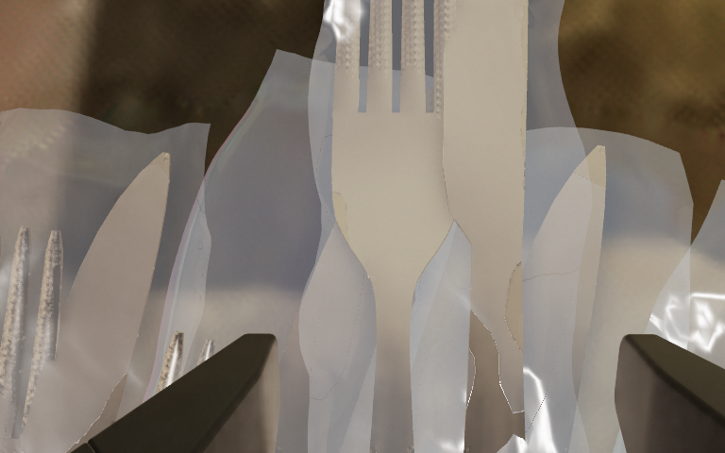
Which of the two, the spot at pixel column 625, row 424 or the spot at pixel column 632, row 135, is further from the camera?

The spot at pixel column 632, row 135.

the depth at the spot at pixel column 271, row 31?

6.2 inches.

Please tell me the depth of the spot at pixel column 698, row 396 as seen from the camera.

3.4 inches.

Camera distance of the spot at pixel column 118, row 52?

6.2 inches.

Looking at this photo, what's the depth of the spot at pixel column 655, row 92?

6.1 inches.

